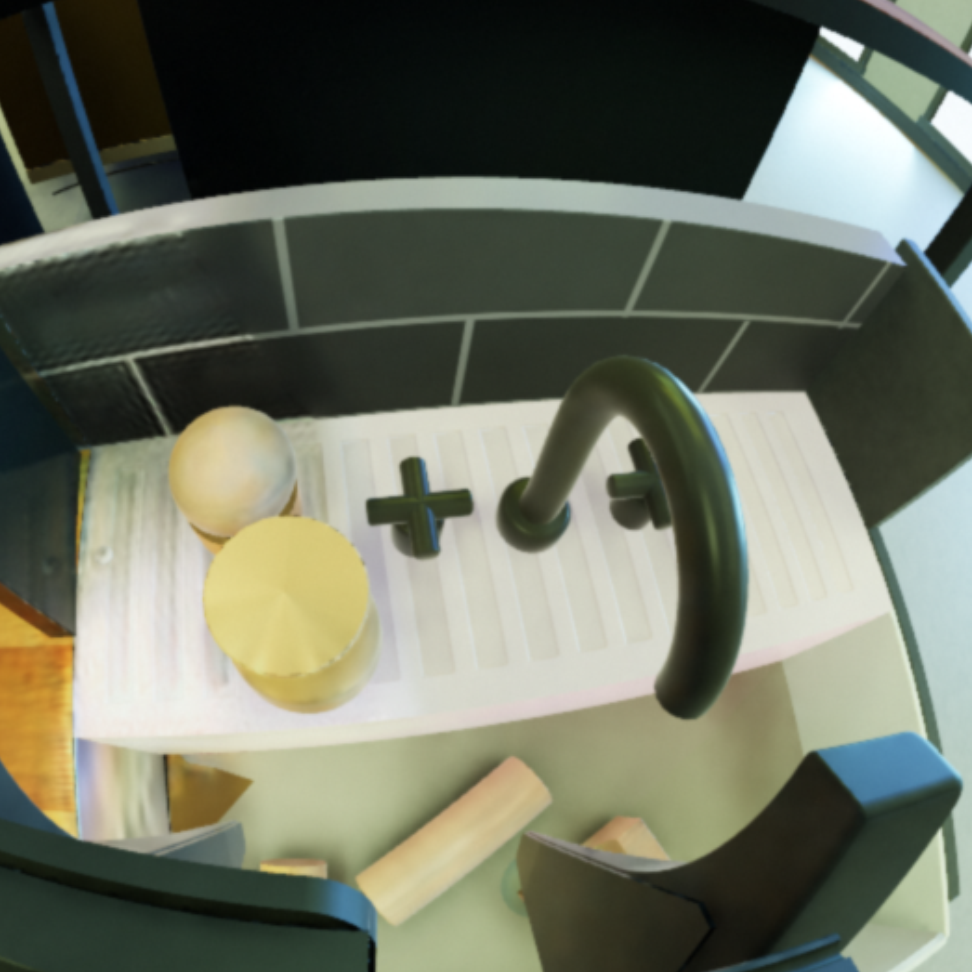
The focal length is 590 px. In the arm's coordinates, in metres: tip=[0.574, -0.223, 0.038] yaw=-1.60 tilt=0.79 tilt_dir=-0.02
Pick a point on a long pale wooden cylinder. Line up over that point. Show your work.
Long pale wooden cylinder: at (443, 853)
Where the gripper would land: (381, 817)
Gap right in the image ≈ 0.025 m
Gap up in the image ≈ -0.013 m
Image right, in the arm's axes = (cos(yaw), sin(yaw)) = (cos(-1.60), sin(-1.60)) = (-0.029, -1.000)
Image up, in the arm's axes = (-sin(yaw), cos(yaw)) = (1.000, -0.029)
Move = gap right × image right + gap up × image up = 0.025 × (-0.029, -1.000) + (-0.013) × (1.000, -0.029) = (-0.014, -0.025) m
New position = tip + move = (0.574, -0.223) + (-0.014, -0.025) = (0.560, -0.248) m
Length of the move = √((-0.014)² + (-0.025)²) = 0.029 m
Lined up to begin with (within 0.02 m)? 0.029 ≥ 0.02, so no
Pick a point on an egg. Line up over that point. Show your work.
Egg: at (229, 482)
Where the gripper would land: (381, 817)
Gap right in the image ≈ -0.048 m
Gap up in the image ≈ 0.097 m
Image right, in the arm's axes = (cos(yaw), sin(yaw)) = (cos(-1.60), sin(-1.60)) = (-0.029, -1.000)
Image up, in the arm's axes = (-sin(yaw), cos(yaw)) = (1.000, -0.029)
Move = gap right × image right + gap up × image up = -0.048 × (-0.029, -1.000) + 0.097 × (1.000, -0.029) = (0.098, 0.045) m
New position = tip + move = (0.574, -0.223) + (0.098, 0.045) = (0.672, -0.178) m
Length of the move = √(0.098² + 0.045²) = 0.108 m
Lined up to begin with (within 0.02 m)? 0.108 ≥ 0.02, so no
